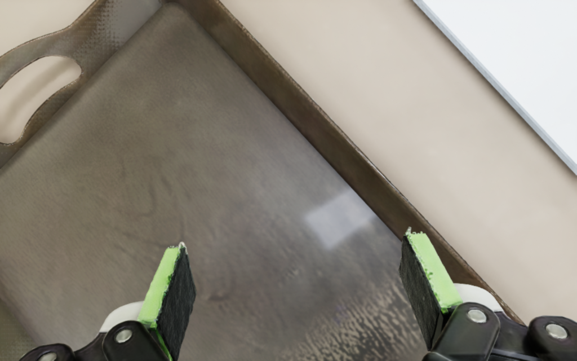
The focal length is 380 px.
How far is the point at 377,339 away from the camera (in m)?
0.25

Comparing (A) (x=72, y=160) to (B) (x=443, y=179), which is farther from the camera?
(A) (x=72, y=160)

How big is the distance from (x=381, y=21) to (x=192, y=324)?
24.6 centimetres

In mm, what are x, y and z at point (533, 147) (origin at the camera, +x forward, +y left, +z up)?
(242, -157, 21)

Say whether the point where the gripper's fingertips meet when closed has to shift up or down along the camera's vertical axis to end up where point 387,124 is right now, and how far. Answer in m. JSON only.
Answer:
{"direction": "up", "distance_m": 0.063}

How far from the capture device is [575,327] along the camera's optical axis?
99mm

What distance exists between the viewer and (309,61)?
0.26m

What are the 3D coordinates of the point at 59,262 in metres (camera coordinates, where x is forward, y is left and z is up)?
(0.279, 0.169, -0.060)

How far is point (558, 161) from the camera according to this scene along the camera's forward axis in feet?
0.79

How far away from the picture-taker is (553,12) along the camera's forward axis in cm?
23.1

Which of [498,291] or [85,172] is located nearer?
[498,291]

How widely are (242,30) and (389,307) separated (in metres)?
0.20

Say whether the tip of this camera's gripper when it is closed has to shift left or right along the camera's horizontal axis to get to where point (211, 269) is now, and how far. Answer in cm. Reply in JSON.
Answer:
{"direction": "left", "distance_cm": 5.7}

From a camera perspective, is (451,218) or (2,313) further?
(2,313)

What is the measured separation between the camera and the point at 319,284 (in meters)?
0.25

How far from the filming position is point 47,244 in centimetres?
28.1

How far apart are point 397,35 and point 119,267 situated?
0.832 feet

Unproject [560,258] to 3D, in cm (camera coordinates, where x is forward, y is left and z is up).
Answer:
(23.9, -17.2, -4.9)

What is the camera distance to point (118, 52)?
27.7 centimetres

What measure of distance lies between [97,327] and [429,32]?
0.31 m

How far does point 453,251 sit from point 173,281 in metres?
0.16

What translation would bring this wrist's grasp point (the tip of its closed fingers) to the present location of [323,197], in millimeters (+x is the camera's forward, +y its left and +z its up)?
(92, -21, 15)

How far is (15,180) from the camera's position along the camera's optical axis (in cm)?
28.6

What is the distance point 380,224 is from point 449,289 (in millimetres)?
132

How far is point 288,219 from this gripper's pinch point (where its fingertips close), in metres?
0.10
